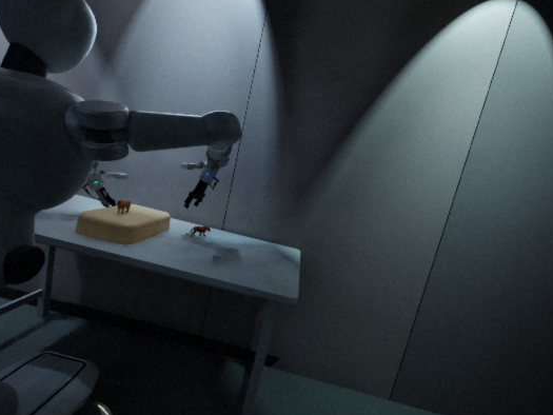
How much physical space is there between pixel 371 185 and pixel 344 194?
5.83 inches

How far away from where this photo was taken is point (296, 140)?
1.415 m

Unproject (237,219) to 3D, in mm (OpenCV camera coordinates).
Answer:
(-221, 71, 1505)

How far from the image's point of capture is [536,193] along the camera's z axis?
1.286m

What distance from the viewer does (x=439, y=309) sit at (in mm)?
1411

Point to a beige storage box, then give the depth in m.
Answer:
(103, 224), 1.020 m

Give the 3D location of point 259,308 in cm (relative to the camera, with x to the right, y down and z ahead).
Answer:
(-9.7, 60.2, 154.5)

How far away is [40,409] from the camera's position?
84.0 centimetres

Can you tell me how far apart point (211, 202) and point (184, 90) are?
63.7cm

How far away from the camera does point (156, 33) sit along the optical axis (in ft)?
4.760

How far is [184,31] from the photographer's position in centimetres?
143.0

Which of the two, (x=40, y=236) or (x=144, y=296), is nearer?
(x=40, y=236)

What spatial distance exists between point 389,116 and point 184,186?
46.97 inches

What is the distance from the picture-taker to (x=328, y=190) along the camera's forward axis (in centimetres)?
142.1

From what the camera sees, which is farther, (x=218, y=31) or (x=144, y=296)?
(x=144, y=296)

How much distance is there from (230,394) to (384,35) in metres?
2.012

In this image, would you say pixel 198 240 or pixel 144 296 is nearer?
pixel 198 240

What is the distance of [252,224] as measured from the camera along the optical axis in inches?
58.93
